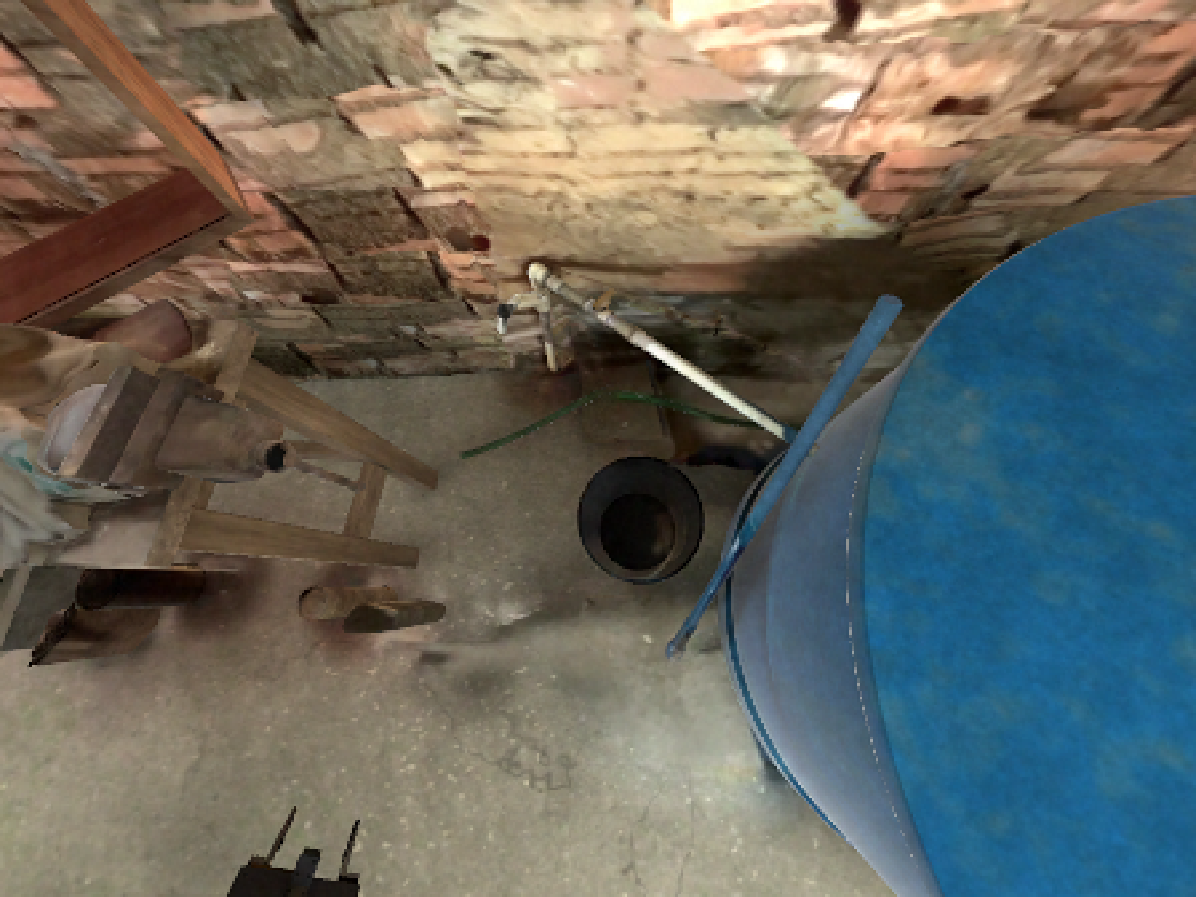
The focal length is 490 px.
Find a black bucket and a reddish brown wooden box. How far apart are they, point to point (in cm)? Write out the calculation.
Black bucket: pixel (658, 505), depth ≈ 118.8 cm
Reddish brown wooden box: pixel (182, 230), depth ≈ 57.2 cm
Gap across the image ≈ 77.3 cm
Depth gap = 118.8 − 57.2 = 61.6 cm
Straight-line distance = √(gap across the image² + depth gap²) = √(77.3² + 61.6²) = 98.8 cm
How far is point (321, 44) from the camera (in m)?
0.578
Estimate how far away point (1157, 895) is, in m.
0.324
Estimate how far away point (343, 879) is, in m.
0.680
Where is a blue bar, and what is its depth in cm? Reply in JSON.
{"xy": [775, 487], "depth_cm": 64.3}
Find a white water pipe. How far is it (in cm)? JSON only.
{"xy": [722, 391], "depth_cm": 81.4}
